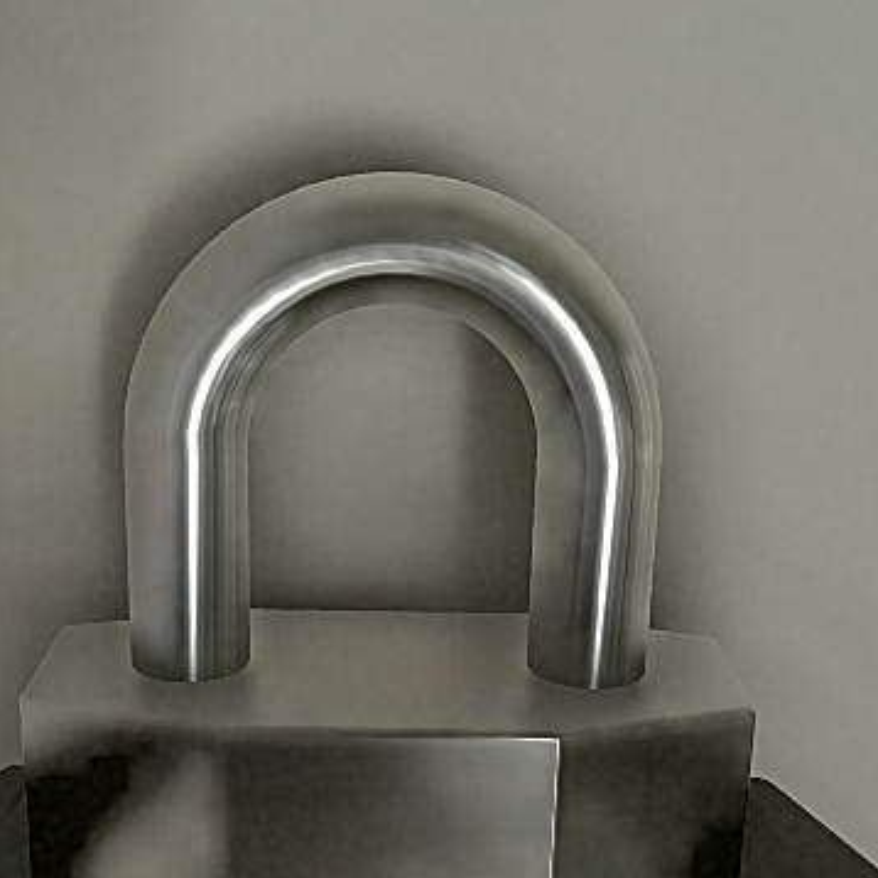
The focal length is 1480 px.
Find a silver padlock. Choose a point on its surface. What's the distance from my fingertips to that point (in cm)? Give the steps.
Where the fingertips would meet: pixel (386, 831), depth ≈ 11.8 cm
Silver padlock: pixel (396, 847), depth ≈ 10.4 cm
Forward = object depth − fingertip depth = 10.4 − 11.8 = -1.4 cm
Right of the fingertips ≈ 0.1 cm
Down from the fingertips ≈ -0.2 cm
Total distance = √(forward² + right² + down²) = √((-1.4)² + 0.1² + (-0.2)²) = 1.4 cm
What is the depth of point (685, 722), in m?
0.10
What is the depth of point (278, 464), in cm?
12.5
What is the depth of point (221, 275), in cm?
10.0
